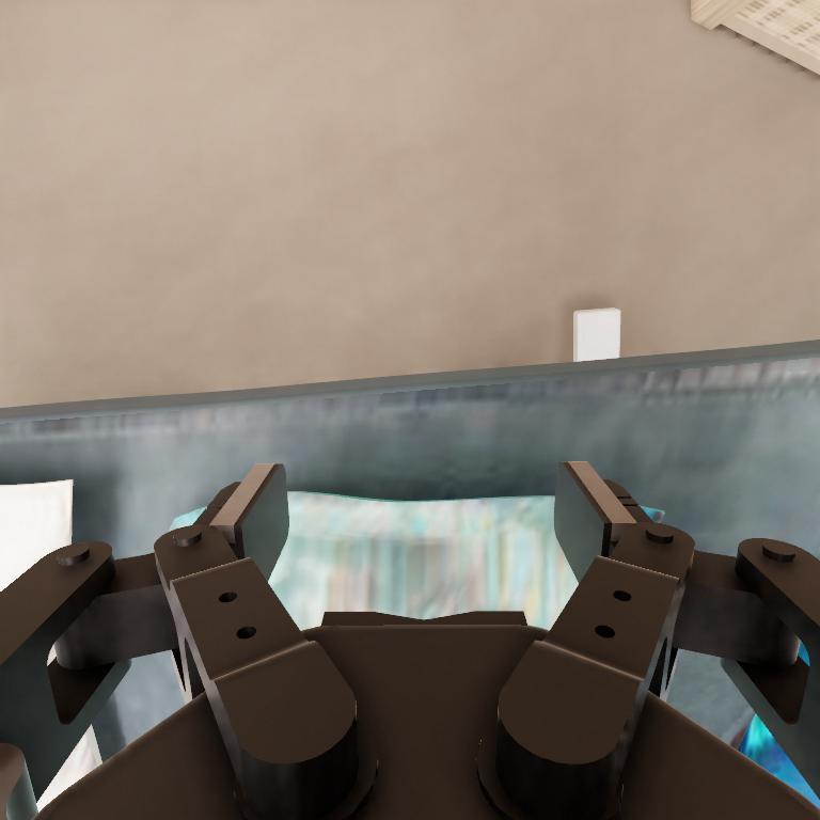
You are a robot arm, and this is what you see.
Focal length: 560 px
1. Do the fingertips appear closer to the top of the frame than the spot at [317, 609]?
Yes.
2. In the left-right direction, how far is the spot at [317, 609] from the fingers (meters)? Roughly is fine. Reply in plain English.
The TCP must translate sideways to align with the spot at [317, 609], by 0.04 m to the left.
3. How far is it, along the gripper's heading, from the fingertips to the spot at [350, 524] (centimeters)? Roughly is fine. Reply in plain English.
The fingertips would draw level with the spot at [350, 524] after a forward move of 4 cm.
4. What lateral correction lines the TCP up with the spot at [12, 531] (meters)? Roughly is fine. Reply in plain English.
The lateral offset of the spot at [12, 531] from the gripper fingertips is 0.14 m to the left.
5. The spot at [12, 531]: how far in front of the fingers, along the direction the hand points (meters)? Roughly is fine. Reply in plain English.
The approach-axis offset between the TCP and the spot at [12, 531] is 0.03 m.
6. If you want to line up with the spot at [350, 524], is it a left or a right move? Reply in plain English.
Relative to the gripper, the spot at [350, 524] is on the left.
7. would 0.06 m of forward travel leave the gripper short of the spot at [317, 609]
No
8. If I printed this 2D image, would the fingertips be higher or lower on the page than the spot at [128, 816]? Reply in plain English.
The fingertips are higher in the 2D image.
